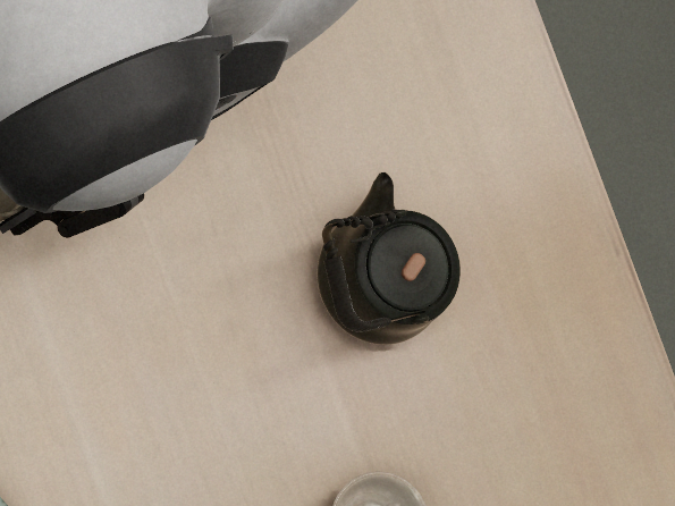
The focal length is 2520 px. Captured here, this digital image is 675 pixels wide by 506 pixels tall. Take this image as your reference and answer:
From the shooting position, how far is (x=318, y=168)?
5.954 feet

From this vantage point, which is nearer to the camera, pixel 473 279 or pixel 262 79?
pixel 262 79

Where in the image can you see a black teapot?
[376,317]

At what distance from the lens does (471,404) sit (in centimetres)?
183.2

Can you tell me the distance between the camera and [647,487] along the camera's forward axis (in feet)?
6.153

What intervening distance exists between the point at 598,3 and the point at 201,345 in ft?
3.605

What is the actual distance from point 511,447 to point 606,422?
8.1 cm

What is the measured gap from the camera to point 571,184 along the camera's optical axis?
1890 mm

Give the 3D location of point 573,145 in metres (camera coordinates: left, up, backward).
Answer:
(-0.176, 0.080, -1.896)

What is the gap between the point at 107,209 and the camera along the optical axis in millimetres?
1614

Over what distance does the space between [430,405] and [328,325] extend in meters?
0.096

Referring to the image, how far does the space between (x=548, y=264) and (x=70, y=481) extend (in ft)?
1.321

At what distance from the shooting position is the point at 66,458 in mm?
1711

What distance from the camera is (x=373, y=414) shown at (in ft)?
5.910

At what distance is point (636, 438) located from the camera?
6.163 feet

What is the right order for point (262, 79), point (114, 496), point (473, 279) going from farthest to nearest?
point (473, 279) → point (114, 496) → point (262, 79)

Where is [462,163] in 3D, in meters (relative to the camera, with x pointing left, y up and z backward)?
(-0.092, 0.065, -1.859)

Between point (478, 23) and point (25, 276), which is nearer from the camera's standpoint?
point (25, 276)
